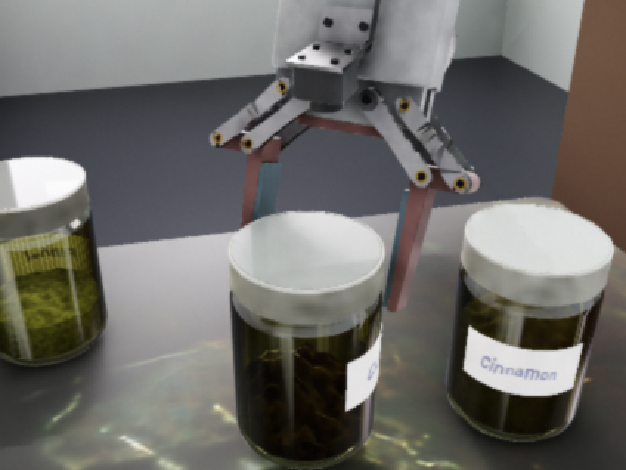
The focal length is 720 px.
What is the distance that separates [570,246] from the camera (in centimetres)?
37.6

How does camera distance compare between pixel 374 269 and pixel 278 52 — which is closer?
pixel 374 269

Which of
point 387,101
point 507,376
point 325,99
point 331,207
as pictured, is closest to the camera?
point 325,99

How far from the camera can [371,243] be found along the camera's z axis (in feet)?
1.17

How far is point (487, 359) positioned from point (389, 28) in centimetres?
18.0

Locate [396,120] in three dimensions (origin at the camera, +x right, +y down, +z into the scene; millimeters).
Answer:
(40, -55, 348)

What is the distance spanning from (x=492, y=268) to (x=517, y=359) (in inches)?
2.07

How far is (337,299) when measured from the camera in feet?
1.07

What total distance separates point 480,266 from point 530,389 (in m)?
0.07

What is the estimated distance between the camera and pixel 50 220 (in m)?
0.42

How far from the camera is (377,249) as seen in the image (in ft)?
1.16

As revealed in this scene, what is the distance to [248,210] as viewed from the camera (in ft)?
1.26

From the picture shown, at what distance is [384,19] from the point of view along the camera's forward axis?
1.104 feet

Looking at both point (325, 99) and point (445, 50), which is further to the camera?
point (445, 50)

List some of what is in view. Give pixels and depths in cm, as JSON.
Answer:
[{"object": "clear fennel jar", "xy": [36, 299], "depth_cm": 43.6}, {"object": "cinnamon jar", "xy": [504, 377], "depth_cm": 38.7}]

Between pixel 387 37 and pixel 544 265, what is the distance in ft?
0.44

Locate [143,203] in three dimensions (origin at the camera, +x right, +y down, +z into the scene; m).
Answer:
(-0.534, -0.101, 2.290)

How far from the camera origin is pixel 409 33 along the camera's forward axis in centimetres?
33.3
